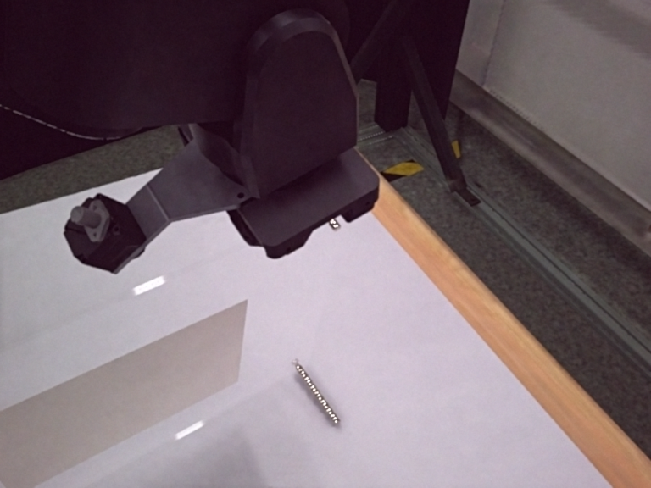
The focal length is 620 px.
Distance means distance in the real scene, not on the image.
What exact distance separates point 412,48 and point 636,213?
76.7cm

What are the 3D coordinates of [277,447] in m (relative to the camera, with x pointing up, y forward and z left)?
(-0.175, 0.535, 0.041)

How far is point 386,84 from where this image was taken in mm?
1803

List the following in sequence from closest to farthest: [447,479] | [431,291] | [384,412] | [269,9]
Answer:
1. [269,9]
2. [447,479]
3. [384,412]
4. [431,291]

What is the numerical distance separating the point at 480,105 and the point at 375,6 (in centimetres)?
48.4

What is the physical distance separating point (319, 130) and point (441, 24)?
5.741ft

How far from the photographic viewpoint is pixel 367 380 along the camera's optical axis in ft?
1.92

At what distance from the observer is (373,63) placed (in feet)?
6.92

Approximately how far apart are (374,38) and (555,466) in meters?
1.30

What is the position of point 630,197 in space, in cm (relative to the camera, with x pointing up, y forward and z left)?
(13.1, 176.4, -86.5)

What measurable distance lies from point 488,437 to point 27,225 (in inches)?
21.98

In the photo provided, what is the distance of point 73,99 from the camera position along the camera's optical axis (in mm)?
197

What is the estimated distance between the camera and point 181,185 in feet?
0.97

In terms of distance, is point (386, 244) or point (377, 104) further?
point (377, 104)

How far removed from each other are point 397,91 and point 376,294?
1.26m

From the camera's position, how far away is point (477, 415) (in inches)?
22.03

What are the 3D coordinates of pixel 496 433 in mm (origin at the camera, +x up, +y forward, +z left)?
(-167, 547, -150)

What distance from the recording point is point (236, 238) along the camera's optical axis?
0.72 metres

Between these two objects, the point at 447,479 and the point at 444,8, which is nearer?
the point at 447,479

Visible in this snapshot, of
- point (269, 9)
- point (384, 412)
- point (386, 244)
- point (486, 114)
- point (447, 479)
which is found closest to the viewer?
point (269, 9)

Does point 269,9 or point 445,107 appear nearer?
point 269,9

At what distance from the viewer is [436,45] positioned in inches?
75.86

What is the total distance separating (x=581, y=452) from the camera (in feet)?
1.76
